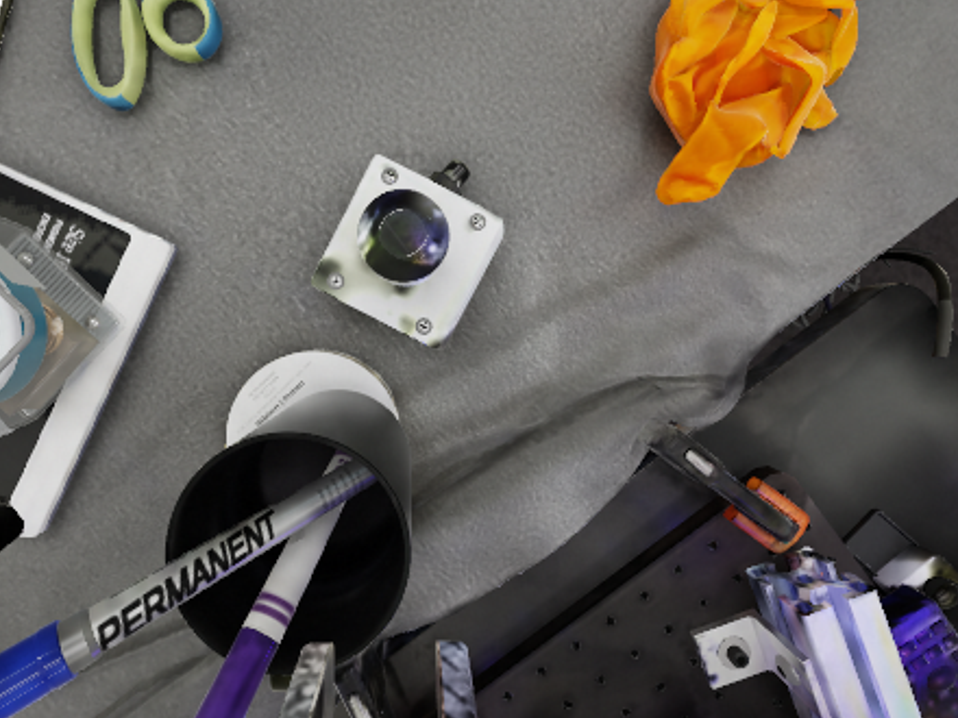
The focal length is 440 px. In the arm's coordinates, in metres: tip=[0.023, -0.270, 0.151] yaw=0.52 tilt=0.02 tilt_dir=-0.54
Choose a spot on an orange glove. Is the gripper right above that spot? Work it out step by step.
Orange glove: at (767, 83)
Spot straight below the gripper: (401, 506)
Gap right in the image ≈ 0.191 m
Gap up in the image ≈ 0.207 m
Image right, in the arm's axes = (cos(yaw), sin(yaw)) = (cos(0.52), sin(0.52)) = (0.868, 0.497)
Image up, in the arm's axes = (-sin(yaw), cos(yaw)) = (-0.497, 0.868)
Move = gap right · image right + gap up · image up = 0.191 · (0.868, 0.497) + 0.207 · (-0.497, 0.868) = (0.063, 0.275) m
Goal = tip + move = (0.023, -0.270) + (0.063, 0.275) = (0.086, 0.005) m
Distance to move = √(0.063² + 0.275²) = 0.282 m
Lined up (within 0.02 m)? 0.282 ≥ 0.02, so no
